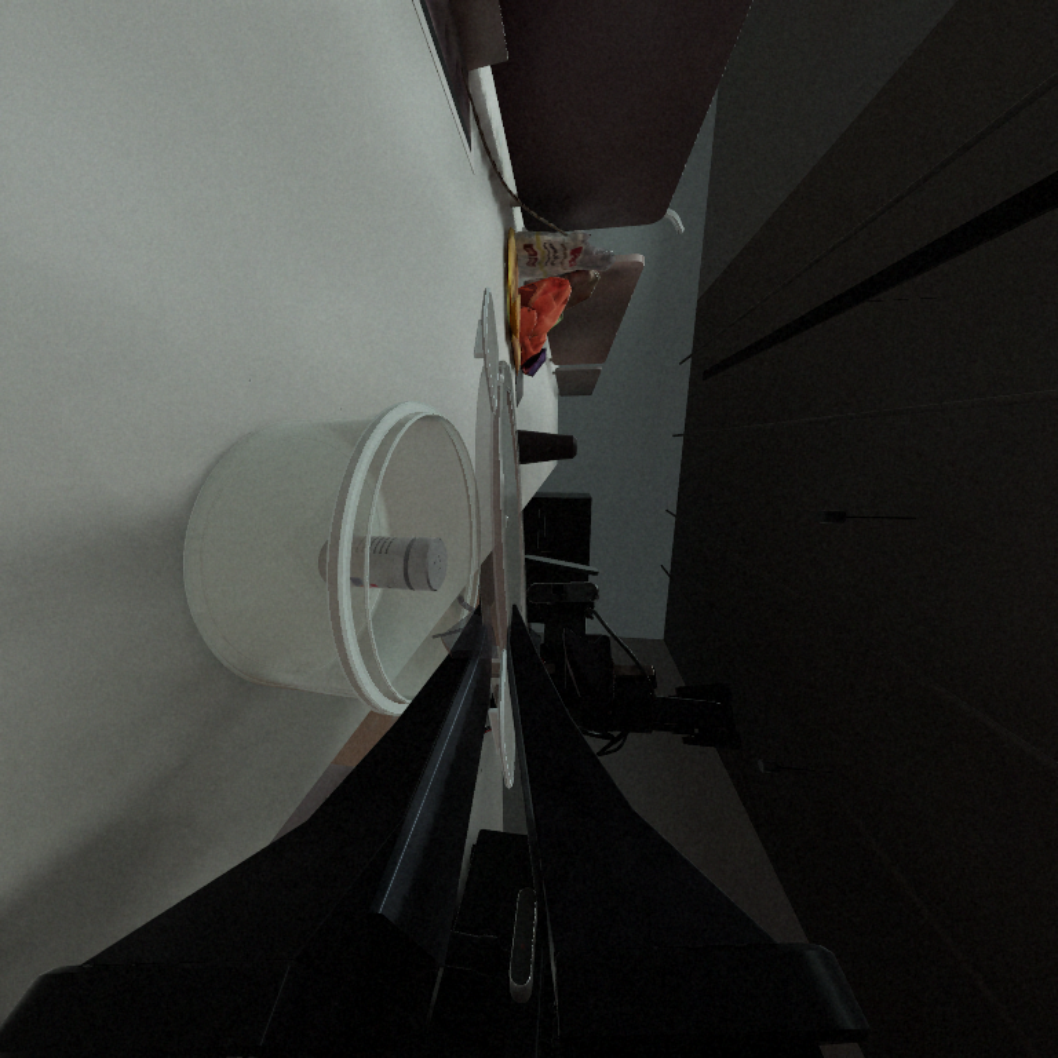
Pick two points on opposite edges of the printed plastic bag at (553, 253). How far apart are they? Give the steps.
Actual size ≈ 22.3 cm
Edges: (518, 255), (612, 252)
Apparent size = √((612 - 518)² + (255 - 252)²) = 94 px
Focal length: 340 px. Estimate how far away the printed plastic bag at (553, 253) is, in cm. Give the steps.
Depth = focal length × actual size / apparent size = 340 × 22.3 / 94 = 80.7 cm
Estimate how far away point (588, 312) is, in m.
1.33
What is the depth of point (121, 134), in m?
0.11
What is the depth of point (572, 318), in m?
1.40
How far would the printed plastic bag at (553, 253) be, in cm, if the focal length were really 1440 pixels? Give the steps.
Depth = focal length × actual size / apparent size = 1440 × 22.3 / 94 = 341.6 cm
